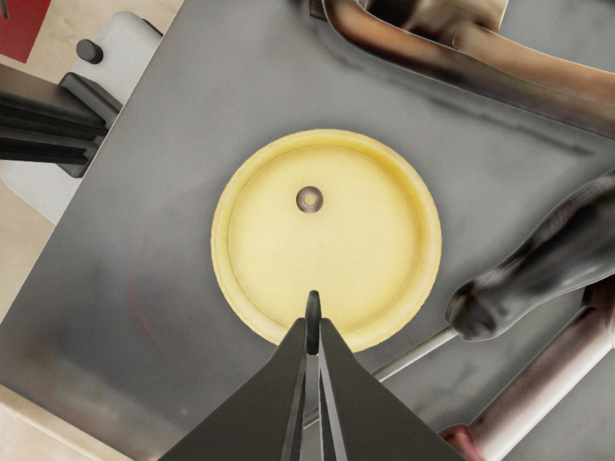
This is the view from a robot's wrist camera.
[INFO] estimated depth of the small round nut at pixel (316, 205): 14.9 cm.
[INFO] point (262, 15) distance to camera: 14.8 cm.
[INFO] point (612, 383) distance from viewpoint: 16.4 cm.
